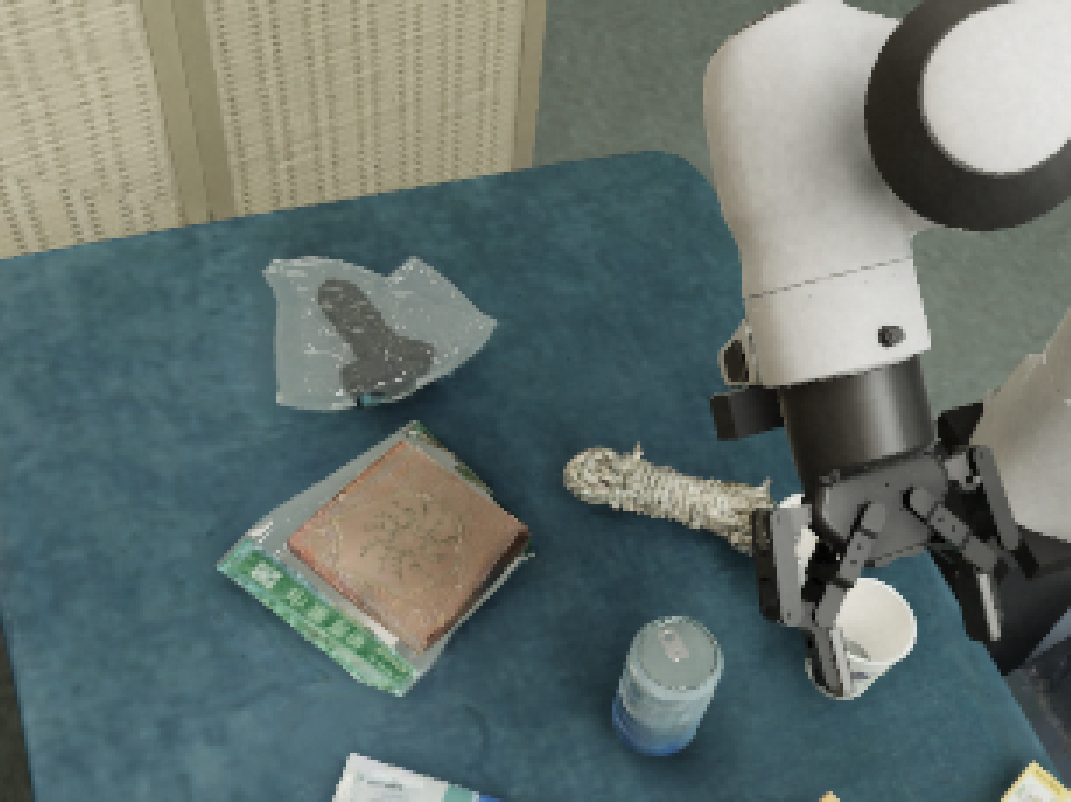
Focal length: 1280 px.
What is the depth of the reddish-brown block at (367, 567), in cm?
101.3
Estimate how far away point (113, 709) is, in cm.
90.3
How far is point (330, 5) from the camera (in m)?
1.52
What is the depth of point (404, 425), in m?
1.08
